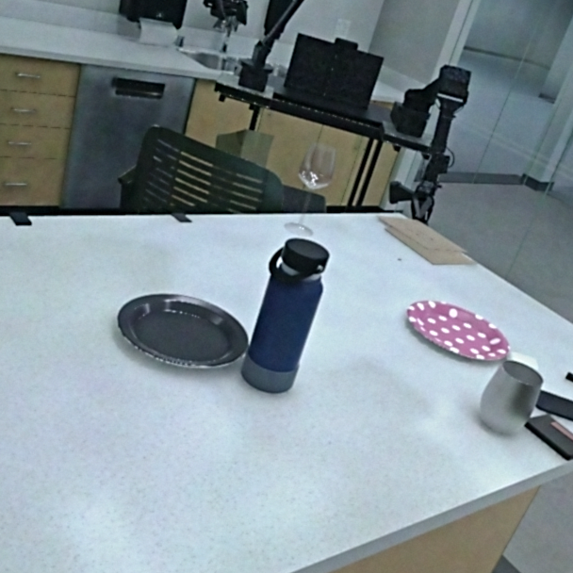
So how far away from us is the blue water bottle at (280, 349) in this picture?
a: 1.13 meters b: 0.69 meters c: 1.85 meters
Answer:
a: 1.13 meters
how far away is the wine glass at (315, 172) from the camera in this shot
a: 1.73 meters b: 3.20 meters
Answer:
a: 1.73 meters
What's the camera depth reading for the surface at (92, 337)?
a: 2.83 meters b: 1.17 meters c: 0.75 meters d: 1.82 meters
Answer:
b: 1.17 meters
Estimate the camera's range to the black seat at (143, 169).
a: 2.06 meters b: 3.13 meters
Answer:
a: 2.06 meters
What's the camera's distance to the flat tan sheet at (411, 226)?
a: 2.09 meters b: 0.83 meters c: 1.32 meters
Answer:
a: 2.09 meters
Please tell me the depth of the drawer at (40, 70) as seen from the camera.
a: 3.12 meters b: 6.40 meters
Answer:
a: 3.12 meters
